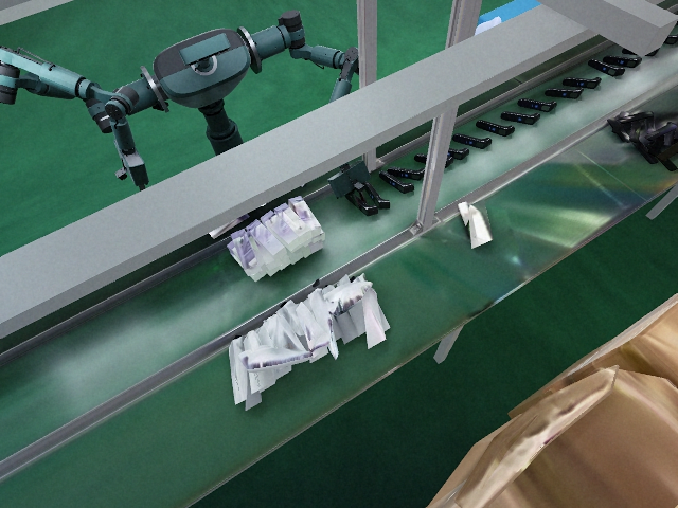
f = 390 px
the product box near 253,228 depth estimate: 4.4 feet
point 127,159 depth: 3.8 feet
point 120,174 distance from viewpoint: 4.0 feet
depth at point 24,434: 3.9 feet
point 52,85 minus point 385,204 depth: -1.4 feet
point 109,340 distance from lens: 4.3 feet
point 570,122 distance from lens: 5.5 feet
